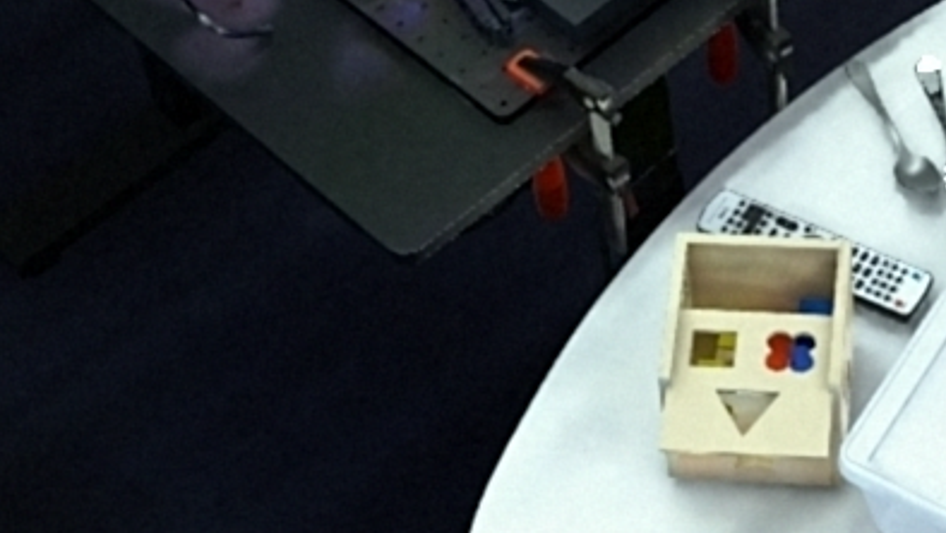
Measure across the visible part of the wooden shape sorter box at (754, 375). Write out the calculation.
Physical span ≈ 19.8 cm
Endpoints: (750, 482), (761, 235)
Span in pixels = √((761 − 750)² + (482 − 235)²) = 247 px
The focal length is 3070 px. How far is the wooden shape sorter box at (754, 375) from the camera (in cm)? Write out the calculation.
Distance = focal length × physical span ÷ span in pixels = 3070 × 19.8 ÷ 247 = 246.1 cm
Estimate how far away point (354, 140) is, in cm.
250.0
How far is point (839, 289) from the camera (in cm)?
239.2
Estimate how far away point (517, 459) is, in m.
2.470
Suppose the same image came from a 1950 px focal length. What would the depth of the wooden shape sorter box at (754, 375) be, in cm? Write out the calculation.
Distance = focal length × physical span ÷ span in pixels = 1950 × 19.8 ÷ 247 = 156.3 cm
